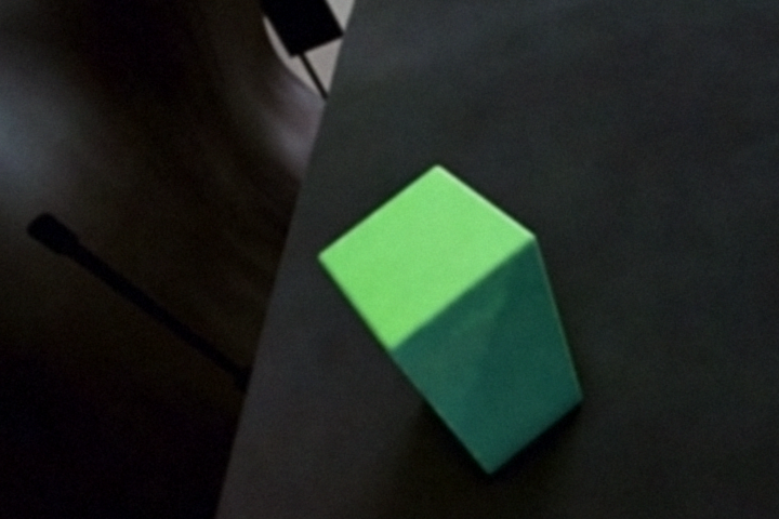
The green block is roughly 2.8 centimeters across.
